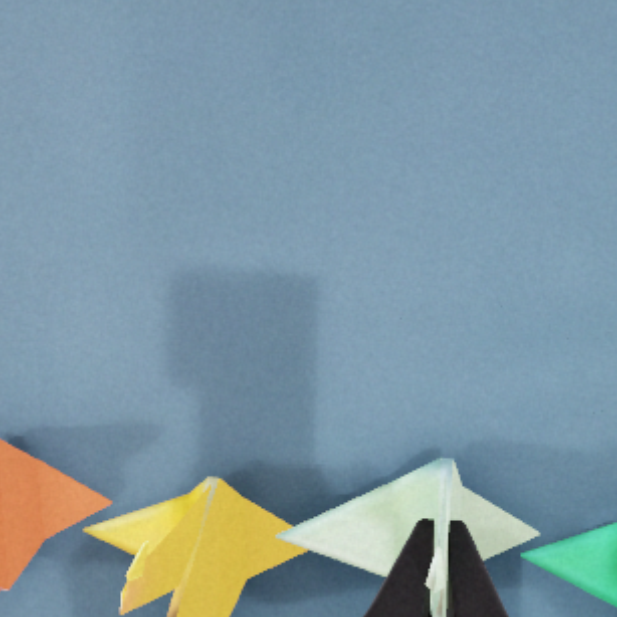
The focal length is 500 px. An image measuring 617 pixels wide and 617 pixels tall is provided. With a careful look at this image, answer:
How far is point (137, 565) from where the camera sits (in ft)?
0.296

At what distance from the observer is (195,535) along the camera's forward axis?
10.8cm

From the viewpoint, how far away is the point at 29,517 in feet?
0.448

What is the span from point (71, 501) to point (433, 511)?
90 millimetres

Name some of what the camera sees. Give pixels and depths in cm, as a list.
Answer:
- yellow crane (181, 531): 10.4 cm
- pale green crane (368, 537): 11.0 cm

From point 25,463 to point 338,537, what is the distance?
0.254 feet

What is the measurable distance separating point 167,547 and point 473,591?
0.058 m

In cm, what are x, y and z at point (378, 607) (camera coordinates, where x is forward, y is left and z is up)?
(6.7, -1.1, -4.3)

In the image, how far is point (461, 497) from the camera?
0.342 ft

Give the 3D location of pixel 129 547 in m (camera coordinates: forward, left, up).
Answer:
(0.132, 0.040, -0.061)

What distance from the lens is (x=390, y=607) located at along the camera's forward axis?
67 millimetres

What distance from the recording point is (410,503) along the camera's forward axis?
10.4cm

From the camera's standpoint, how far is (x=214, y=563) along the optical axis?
0.115 meters

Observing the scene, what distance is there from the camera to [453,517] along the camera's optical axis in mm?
100
